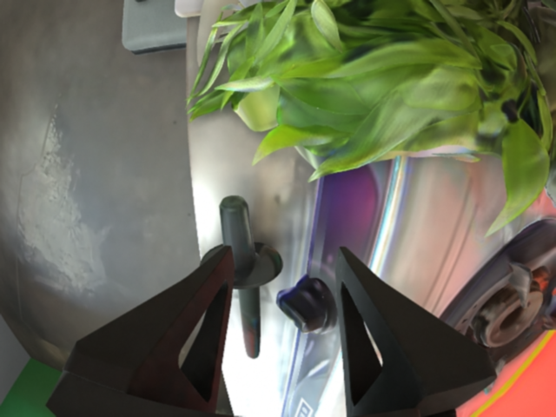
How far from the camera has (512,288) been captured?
0.18 m

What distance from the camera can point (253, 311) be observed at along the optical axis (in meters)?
0.28

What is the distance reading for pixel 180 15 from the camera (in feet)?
0.58

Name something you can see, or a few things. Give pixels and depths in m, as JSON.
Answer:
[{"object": "blender tamper", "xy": [249, 269], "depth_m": 0.237}, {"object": "green leaf", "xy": [391, 123], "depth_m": 0.110}]

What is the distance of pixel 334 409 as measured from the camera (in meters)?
0.24

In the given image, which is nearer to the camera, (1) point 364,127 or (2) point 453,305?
(1) point 364,127

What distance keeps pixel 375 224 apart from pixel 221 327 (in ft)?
0.35

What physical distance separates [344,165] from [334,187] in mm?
39

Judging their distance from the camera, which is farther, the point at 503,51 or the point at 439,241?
the point at 439,241

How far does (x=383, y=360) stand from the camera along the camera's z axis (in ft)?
0.18

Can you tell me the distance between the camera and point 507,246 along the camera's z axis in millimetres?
149

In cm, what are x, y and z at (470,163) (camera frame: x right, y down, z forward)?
(11.1, -2.6, 12.7)

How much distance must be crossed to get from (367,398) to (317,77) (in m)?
0.13

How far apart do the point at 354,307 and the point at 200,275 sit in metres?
0.06

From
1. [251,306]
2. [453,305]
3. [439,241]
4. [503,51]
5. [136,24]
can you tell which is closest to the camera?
[503,51]

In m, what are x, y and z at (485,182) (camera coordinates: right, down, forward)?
(0.127, -0.016, 0.132)

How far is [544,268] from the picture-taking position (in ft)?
0.59

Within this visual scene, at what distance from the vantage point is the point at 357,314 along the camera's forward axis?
95 millimetres
